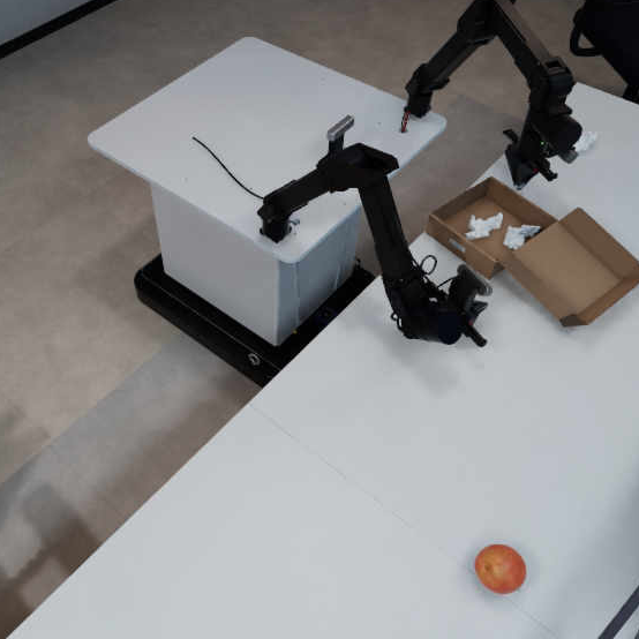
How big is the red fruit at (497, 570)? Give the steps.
True size ≈ 7.4 cm
Edge pixels: (483, 585), (517, 551)
Apparent size = √((517 - 483)² + (585 - 551)²) = 48 px
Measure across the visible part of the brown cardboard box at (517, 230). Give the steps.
True size ≈ 40.8 cm
Edge pixels: (464, 191), (614, 303)
Apparent size = √((614 - 464)² + (303 - 191)²) = 187 px
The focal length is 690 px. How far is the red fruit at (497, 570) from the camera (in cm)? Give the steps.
Distance = focal length · true size / apparent size = 690 · 7.4 / 48 = 106.4 cm
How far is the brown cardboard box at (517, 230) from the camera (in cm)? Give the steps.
Distance = focal length · true size / apparent size = 690 · 40.8 / 187 = 150.5 cm
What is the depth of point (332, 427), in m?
1.266
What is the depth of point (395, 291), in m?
1.255
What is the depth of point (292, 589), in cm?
108.4
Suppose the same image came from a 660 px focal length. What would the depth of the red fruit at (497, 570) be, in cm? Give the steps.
Distance = focal length · true size / apparent size = 660 · 7.4 / 48 = 101.8 cm
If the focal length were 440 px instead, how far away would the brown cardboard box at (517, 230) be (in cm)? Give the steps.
Distance = focal length · true size / apparent size = 440 · 40.8 / 187 = 96.0 cm
